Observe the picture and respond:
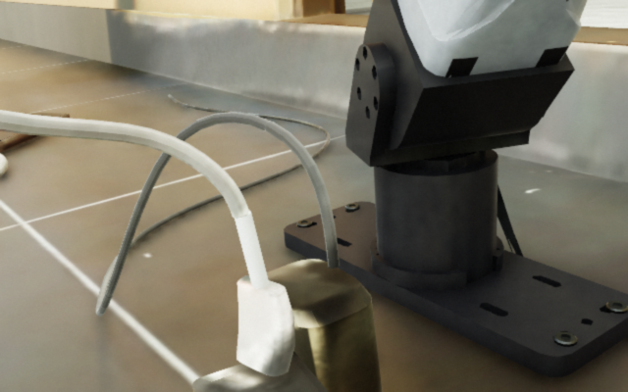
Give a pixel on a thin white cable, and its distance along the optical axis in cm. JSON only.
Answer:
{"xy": [39, 122], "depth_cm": 14.0}

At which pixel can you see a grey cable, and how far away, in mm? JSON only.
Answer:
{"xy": [325, 198], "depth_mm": 202}

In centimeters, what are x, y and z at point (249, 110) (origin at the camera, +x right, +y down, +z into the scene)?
(-7.4, -9.8, 80.9)

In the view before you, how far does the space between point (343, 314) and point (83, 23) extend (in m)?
1.254

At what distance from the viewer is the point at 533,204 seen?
1.552 feet

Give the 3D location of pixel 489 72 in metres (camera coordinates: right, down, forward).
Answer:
(0.069, -0.049, 0.280)

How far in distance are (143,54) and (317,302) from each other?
1005 mm

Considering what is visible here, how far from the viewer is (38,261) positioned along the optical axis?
441 mm

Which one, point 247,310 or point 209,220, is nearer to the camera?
point 247,310

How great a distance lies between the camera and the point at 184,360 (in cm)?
32.2

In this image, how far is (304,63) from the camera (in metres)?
0.775

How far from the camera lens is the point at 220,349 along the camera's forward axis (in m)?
0.329

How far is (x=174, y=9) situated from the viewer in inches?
41.31

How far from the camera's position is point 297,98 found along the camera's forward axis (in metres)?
0.799

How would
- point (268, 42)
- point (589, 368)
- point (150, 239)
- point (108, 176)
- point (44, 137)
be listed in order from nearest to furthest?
1. point (589, 368)
2. point (150, 239)
3. point (108, 176)
4. point (44, 137)
5. point (268, 42)

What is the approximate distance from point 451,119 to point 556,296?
0.103 m

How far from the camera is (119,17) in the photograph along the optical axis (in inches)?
46.33

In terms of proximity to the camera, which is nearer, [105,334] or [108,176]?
[105,334]

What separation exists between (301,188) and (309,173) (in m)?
0.335
